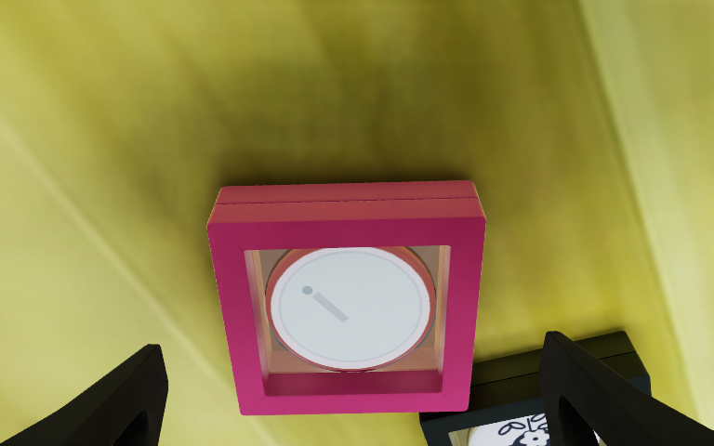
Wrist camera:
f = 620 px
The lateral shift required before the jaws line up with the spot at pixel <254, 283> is 1 inch to the left.
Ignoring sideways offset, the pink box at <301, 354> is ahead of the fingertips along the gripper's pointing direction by 1 inch.
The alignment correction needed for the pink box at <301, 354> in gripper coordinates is 1 inch to the left and 1 inch down.
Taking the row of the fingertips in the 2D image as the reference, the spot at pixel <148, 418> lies below it.
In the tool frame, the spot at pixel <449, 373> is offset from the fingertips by 1 inch to the right, 1 inch down and 1 inch forward.
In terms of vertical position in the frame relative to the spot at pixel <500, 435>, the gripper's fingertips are further up.
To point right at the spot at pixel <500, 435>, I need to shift 2 inches to the right and 2 inches down.
